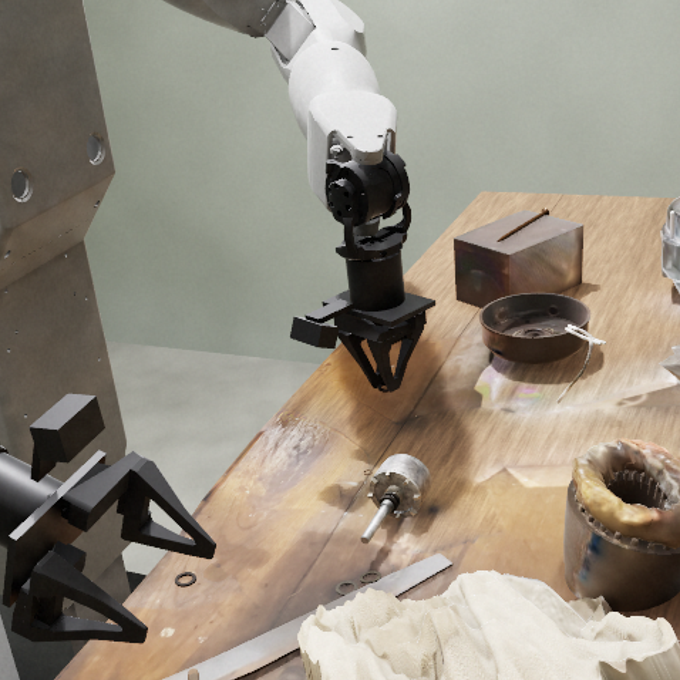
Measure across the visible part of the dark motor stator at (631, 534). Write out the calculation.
Real size ≈ 14.5 cm
Endpoints: (623, 611), (641, 439)
Size in pixels = √((641 - 623)² + (611 - 439)²) = 173 px
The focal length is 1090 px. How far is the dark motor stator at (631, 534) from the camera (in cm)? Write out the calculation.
Distance = focal length × real size / size in pixels = 1090 × 14.5 / 173 = 91.4 cm
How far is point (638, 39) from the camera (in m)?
2.351
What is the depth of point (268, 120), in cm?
280.7
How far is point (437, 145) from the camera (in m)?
2.651
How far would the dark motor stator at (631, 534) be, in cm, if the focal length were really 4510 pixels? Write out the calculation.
Distance = focal length × real size / size in pixels = 4510 × 14.5 / 173 = 378.0 cm
